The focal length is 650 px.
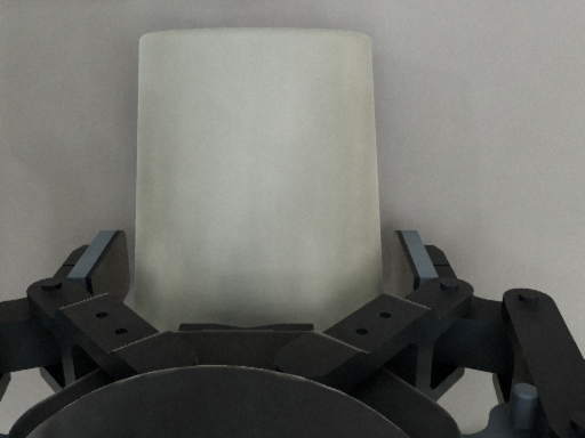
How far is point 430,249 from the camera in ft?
0.656

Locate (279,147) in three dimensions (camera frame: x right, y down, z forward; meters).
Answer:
(-0.003, -0.017, 0.159)

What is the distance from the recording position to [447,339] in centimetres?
16.4

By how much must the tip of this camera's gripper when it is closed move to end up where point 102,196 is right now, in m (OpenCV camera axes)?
(-0.057, -0.018, 0.016)

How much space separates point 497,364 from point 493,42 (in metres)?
0.110

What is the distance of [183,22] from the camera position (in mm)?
216

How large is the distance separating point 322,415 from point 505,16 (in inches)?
6.80

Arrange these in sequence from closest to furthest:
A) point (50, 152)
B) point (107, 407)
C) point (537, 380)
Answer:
point (107, 407)
point (537, 380)
point (50, 152)

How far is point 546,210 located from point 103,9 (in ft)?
0.548

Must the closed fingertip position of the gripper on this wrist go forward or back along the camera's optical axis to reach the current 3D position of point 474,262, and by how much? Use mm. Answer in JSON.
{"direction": "forward", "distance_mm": 21}

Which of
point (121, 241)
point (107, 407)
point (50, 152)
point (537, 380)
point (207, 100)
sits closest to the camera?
point (107, 407)

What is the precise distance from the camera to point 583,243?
0.236 meters

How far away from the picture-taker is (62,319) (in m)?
0.145

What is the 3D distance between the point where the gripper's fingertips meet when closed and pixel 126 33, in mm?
85

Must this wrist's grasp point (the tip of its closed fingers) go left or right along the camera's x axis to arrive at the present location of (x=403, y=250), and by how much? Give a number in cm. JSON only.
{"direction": "right", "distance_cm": 4.3}

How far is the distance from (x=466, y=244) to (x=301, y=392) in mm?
163

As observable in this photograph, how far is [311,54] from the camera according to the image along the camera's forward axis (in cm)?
15.8

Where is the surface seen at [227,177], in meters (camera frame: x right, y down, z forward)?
(-0.016, -0.010, 0.159)

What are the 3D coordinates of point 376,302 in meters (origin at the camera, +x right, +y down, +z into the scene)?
(0.019, 0.019, 0.147)

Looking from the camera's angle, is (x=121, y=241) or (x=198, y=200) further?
(x=121, y=241)

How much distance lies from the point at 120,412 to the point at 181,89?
0.318ft

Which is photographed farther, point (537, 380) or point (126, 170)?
point (126, 170)

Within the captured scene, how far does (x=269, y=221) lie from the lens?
16.1 centimetres

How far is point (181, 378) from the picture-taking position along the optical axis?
0.283 feet

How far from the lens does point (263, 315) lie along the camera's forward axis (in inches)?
6.45

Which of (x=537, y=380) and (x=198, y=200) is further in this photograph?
(x=198, y=200)

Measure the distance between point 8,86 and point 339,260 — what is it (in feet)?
0.438
